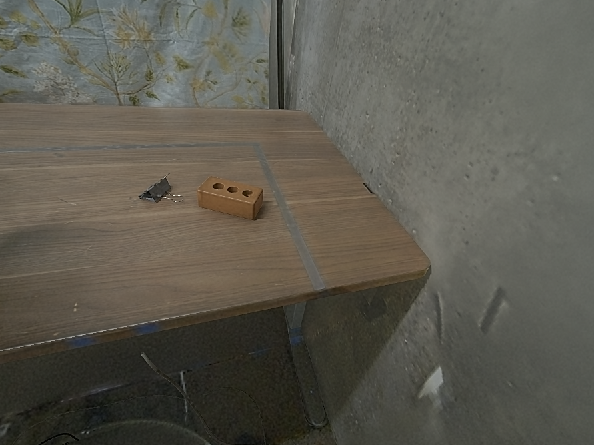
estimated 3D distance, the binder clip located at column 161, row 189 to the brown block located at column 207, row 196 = 10.1cm
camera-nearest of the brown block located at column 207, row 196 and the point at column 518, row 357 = the point at column 518, row 357
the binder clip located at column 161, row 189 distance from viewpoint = 57.7cm
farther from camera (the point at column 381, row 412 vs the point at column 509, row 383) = the point at column 381, row 412
